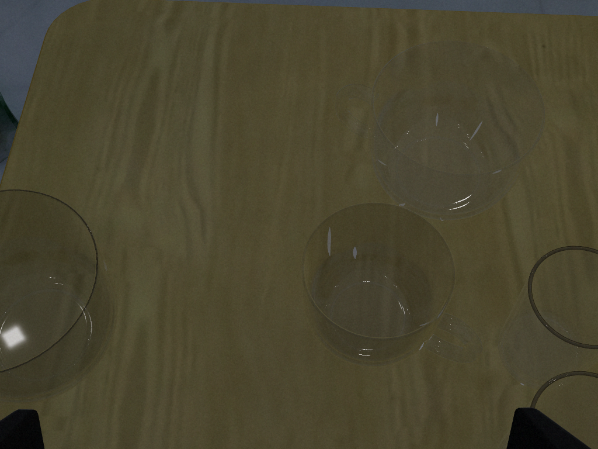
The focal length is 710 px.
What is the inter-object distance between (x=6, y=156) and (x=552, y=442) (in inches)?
56.98

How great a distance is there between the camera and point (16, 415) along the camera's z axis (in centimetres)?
10.5

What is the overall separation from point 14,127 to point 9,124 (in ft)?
0.059

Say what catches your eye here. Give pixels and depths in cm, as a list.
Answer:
- clear cup (424,106): 47.7 cm
- clear glass container (387,251): 41.9 cm

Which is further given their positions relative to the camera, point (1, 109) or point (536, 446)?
point (1, 109)

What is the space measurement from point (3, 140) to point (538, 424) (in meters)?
1.421

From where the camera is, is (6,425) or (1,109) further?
(1,109)

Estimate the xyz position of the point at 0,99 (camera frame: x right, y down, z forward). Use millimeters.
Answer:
(-548, -229, 1309)

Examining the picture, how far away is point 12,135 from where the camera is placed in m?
1.385

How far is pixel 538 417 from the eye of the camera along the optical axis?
0.335ft

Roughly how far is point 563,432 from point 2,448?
0.248ft

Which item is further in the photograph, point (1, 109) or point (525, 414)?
point (1, 109)

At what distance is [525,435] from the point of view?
0.103m

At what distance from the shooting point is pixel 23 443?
0.103 m

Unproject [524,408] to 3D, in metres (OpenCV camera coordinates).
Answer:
(0.033, 0.027, 0.106)

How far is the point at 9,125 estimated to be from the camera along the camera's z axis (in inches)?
53.69

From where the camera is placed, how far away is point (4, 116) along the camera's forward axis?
133.9 centimetres

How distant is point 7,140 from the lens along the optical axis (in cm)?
138.2
